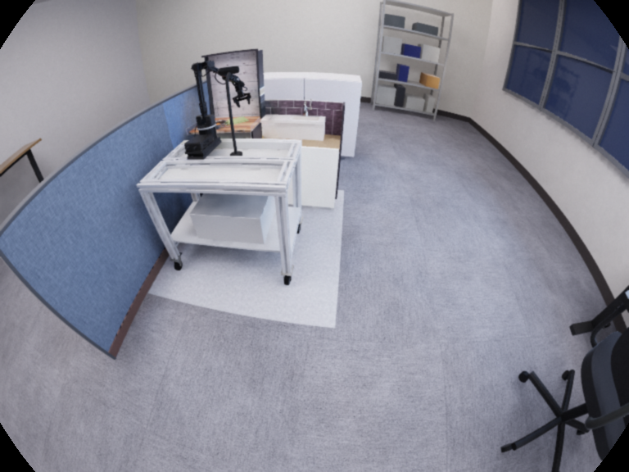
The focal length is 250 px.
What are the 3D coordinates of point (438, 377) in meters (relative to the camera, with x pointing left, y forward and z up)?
(-0.532, 0.872, -0.605)

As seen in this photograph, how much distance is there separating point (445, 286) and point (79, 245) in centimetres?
172.0

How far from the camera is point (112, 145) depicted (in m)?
0.78

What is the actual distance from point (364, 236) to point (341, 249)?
0.611 feet

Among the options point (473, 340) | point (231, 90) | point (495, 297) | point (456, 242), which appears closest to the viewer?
point (473, 340)

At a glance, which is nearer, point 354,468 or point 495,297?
point 354,468

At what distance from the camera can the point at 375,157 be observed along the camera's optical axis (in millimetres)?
2249

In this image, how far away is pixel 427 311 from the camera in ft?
3.65

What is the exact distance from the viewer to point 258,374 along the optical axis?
893 millimetres

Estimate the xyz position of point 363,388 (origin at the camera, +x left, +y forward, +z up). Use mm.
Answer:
(-193, 863, -603)

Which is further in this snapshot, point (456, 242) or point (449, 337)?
point (456, 242)

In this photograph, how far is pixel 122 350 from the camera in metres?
0.88

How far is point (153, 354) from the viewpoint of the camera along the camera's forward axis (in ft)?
2.94

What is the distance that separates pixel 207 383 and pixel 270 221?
80.9cm

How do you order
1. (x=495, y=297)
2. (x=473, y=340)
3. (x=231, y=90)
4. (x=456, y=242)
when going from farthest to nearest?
(x=456, y=242)
(x=231, y=90)
(x=495, y=297)
(x=473, y=340)

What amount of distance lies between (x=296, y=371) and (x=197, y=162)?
98.4 centimetres

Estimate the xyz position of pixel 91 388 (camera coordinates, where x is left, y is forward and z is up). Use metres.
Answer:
(1.060, 0.699, -0.721)

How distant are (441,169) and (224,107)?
1.98 m

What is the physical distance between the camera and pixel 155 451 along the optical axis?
587 millimetres

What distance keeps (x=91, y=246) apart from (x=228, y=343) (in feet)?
2.38

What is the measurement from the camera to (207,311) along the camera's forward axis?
1088mm

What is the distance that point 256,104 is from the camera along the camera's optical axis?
1.36 meters

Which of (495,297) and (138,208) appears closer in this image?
(138,208)
